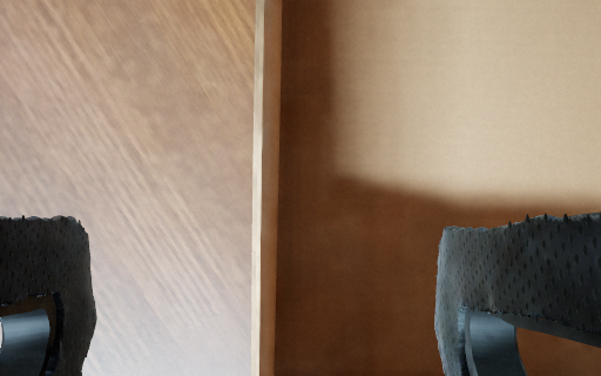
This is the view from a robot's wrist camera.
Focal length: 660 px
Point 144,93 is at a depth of 21.8 cm.
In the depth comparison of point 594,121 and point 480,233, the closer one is point 480,233.
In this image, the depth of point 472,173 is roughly 22.1 cm.
